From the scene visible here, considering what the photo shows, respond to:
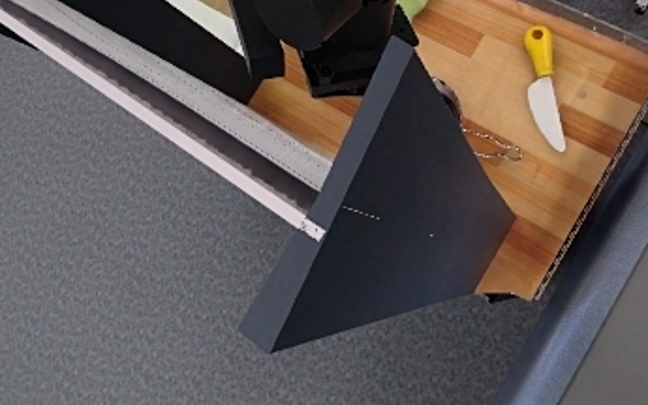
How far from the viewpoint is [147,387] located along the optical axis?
135.7cm

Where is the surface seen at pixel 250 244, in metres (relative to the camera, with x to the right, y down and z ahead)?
(-0.158, 0.089, 1.300)

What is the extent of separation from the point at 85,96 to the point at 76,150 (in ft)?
0.512

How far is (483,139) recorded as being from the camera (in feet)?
1.717

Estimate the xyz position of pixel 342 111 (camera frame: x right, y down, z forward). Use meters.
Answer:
(0.026, -0.106, 0.589)

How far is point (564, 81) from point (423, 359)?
75.4 cm

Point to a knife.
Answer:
(538, 40)

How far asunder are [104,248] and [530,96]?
1.237 m

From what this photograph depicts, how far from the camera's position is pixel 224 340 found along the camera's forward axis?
4.247ft

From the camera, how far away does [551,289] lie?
40.39 inches

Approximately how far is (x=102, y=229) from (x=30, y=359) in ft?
1.183

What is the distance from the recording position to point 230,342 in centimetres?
128.8

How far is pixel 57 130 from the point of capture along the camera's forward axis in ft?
5.191

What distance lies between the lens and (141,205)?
1.435 metres

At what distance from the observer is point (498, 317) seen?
1.060 m
